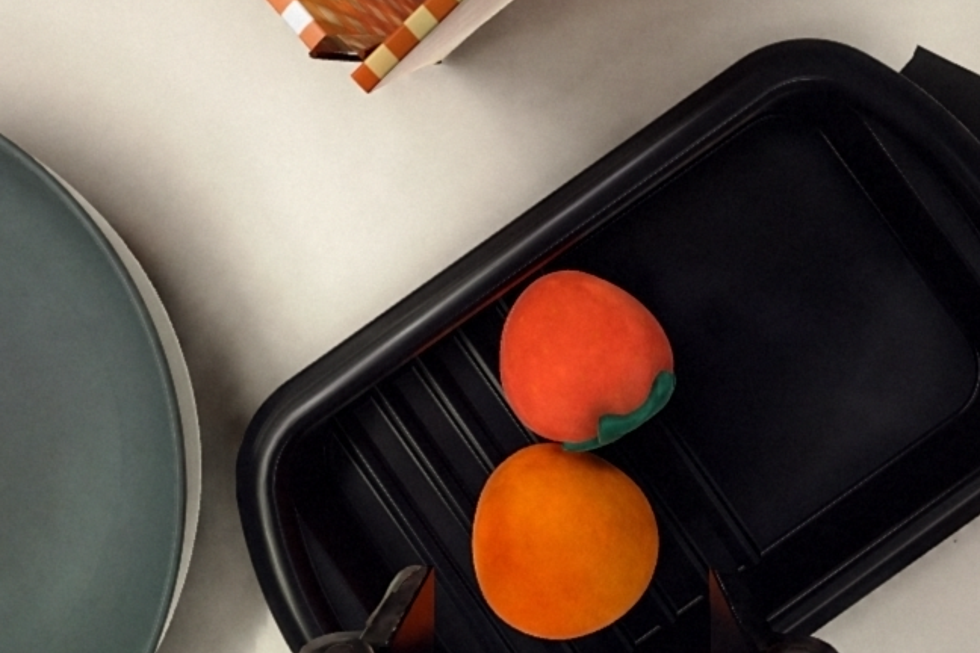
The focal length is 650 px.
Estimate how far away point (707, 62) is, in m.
0.226
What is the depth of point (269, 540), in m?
0.193
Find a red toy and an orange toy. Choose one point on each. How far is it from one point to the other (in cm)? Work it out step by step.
Red toy: at (569, 393), depth ≈ 17.1 cm
Orange toy: at (536, 511), depth ≈ 17.9 cm
Offset across the image ≈ 3.5 cm
Depth offset = 17.9 − 17.1 = 0.8 cm
Distance = √(offset across the image² + depth offset²) = √(3.5² + 0.8²) = 3.6 cm
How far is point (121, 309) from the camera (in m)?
0.218
